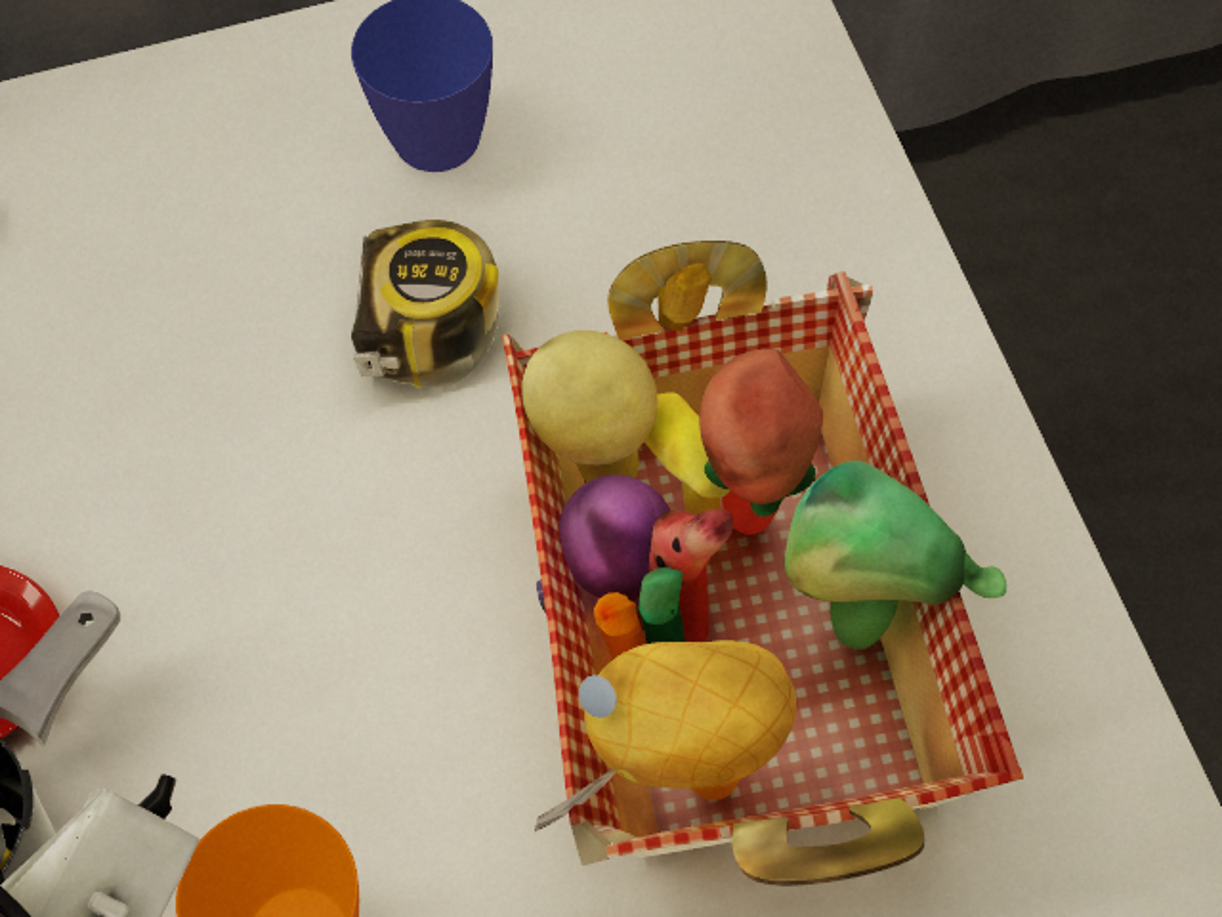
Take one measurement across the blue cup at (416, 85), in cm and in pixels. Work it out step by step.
Real size: about 7.0 cm
Opposite edges: (361, 85), (490, 85)
Size in pixels = 490 - 361 = 129 px
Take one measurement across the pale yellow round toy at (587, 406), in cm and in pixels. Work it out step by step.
Real size: about 6.0 cm
Opposite edges: (525, 406), (656, 406)
Size in pixels = 656 - 525 = 131 px
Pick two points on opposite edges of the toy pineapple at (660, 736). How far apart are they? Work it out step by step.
Real size: about 6.2 cm
Opposite edges: (645, 644), (669, 788)
Size in pixels = sqrt((669 - 645)^2 + (788 - 644)^2) = 146 px
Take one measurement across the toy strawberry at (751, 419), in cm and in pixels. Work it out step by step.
Real size: about 6.6 cm
Opposite edges: (723, 365), (791, 494)
Size in pixels = sqrt((791 - 723)^2 + (494 - 365)^2) = 146 px
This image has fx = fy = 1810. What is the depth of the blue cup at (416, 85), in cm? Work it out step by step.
Distance from the camera = focal length * real size / size in pixels = 1810 * 7.0 / 129 = 98.2 cm
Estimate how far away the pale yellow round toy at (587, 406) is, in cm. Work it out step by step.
Distance from the camera = focal length * real size / size in pixels = 1810 * 6.0 / 131 = 82.9 cm
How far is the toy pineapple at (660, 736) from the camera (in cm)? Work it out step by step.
Distance from the camera = focal length * real size / size in pixels = 1810 * 6.2 / 146 = 76.9 cm
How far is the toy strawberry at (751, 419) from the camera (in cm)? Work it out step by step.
Distance from the camera = focal length * real size / size in pixels = 1810 * 6.6 / 146 = 81.8 cm
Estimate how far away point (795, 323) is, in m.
0.888
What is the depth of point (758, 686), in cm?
73.0
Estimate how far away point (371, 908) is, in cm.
84.2
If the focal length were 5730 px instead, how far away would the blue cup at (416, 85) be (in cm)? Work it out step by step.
Distance from the camera = focal length * real size / size in pixels = 5730 * 7.0 / 129 = 310.9 cm
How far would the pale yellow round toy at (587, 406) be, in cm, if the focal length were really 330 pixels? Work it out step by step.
Distance from the camera = focal length * real size / size in pixels = 330 * 6.0 / 131 = 15.1 cm
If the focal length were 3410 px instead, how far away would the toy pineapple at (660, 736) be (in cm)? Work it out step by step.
Distance from the camera = focal length * real size / size in pixels = 3410 * 6.2 / 146 = 144.8 cm
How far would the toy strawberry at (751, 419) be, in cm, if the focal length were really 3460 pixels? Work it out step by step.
Distance from the camera = focal length * real size / size in pixels = 3460 * 6.6 / 146 = 156.4 cm
